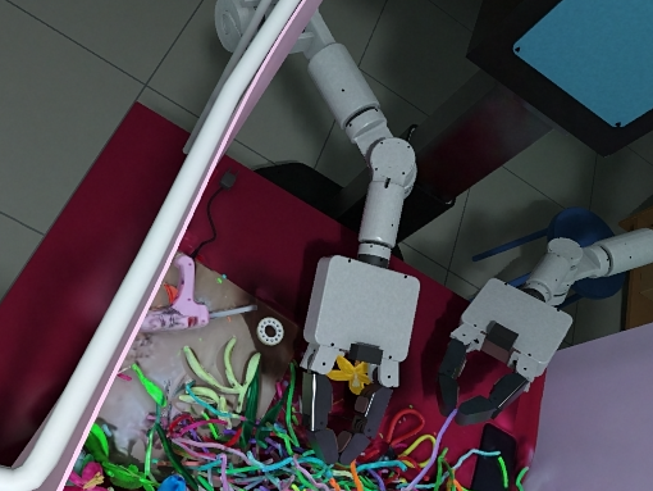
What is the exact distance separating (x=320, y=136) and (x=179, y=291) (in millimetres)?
1363

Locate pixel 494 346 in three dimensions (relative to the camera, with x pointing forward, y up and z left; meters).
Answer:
(1.020, -0.167, -0.277)

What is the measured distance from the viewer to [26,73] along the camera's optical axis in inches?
69.39

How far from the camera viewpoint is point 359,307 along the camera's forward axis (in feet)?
2.844

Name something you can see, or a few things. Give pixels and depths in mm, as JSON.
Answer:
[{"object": "green plant", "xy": [128, 476], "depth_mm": 780}, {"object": "black rectangular block", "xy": [488, 486], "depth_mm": 1062}]

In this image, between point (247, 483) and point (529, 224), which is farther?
point (529, 224)

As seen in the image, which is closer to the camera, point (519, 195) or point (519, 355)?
point (519, 355)

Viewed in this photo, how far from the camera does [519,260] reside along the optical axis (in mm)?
2422

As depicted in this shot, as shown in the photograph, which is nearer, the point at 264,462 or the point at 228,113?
the point at 228,113

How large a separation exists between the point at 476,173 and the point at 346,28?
1512mm

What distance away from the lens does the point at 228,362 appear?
0.919 metres

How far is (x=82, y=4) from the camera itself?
6.359ft

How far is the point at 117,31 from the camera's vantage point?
196.0cm

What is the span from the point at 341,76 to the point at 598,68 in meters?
0.368

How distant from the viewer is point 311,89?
225.4 cm

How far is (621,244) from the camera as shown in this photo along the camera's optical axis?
1243mm

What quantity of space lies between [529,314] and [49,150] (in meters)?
1.349

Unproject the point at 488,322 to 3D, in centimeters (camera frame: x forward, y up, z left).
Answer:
(103.6, -12.9, -27.0)
